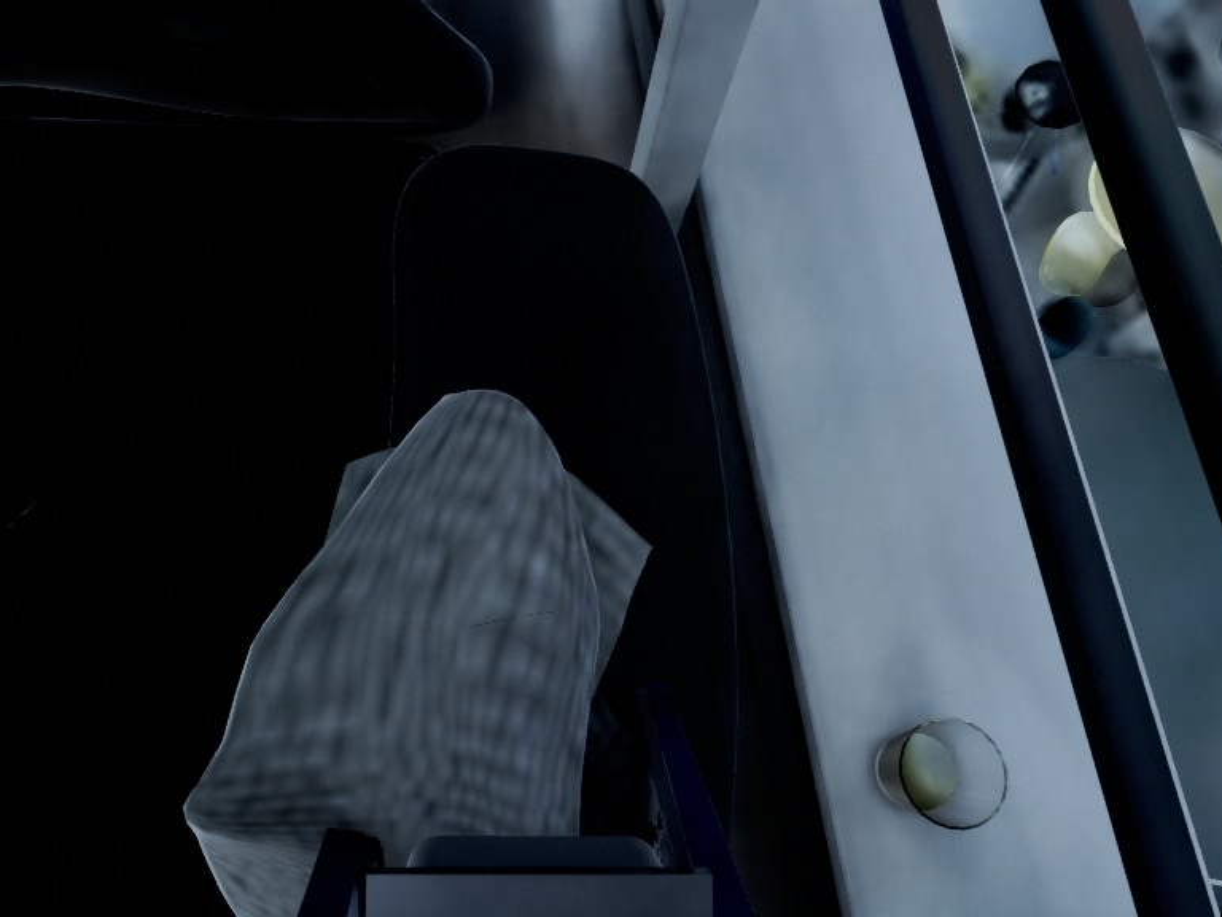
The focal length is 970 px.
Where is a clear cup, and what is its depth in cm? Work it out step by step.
Location: (939, 772)
Edges: (921, 815), (969, 722)
Apparent size = sqrt((969 - 921)^2 + (815 - 722)^2) = 105 px
Real size: about 7.6 cm
Depth = focal length * real size / apparent size = 970 * 7.6 / 105 = 70.2 cm
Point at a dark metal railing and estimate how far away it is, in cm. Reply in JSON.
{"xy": [1135, 129], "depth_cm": 52.7}
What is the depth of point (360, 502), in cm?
16.8
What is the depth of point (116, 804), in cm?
41.4
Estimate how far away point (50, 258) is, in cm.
48.9
